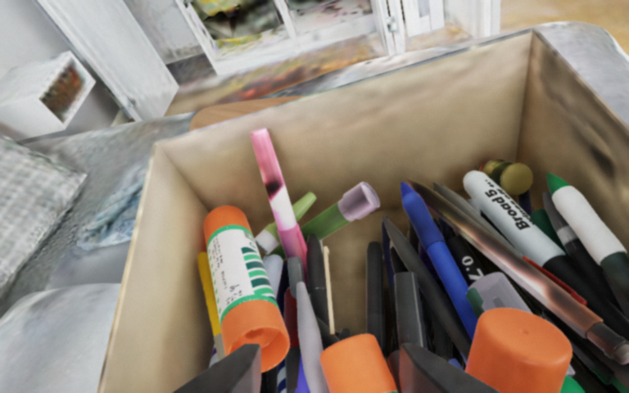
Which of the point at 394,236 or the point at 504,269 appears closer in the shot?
the point at 504,269

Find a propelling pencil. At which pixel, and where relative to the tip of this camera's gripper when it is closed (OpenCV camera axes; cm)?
[529, 280], offset (7.8, -1.1, 5.3)

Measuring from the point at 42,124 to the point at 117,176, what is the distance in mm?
673

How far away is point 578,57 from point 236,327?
119.3cm

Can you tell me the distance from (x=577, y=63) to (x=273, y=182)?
3.591ft

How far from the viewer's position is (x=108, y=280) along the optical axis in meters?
0.99

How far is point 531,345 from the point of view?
117 mm

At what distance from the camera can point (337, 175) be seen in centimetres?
25.0

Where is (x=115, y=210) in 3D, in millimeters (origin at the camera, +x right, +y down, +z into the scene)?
(-531, 38, 1103)

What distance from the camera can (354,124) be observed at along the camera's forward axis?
0.22 metres

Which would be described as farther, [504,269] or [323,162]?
[323,162]

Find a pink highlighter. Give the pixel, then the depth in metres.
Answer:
(281,214), 0.220 metres

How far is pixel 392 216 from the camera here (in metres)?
0.27

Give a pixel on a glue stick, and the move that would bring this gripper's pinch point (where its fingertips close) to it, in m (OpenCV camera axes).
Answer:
[247, 300], offset (-0.032, 0.000, 0.066)

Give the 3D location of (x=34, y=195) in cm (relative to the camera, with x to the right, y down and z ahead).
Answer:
(-77.4, -0.3, 114.7)

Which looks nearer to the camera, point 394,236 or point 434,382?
point 434,382

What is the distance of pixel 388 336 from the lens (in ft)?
0.74

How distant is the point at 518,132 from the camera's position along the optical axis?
241 millimetres

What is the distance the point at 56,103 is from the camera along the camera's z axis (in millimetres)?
1660

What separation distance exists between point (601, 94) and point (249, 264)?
99.7 centimetres
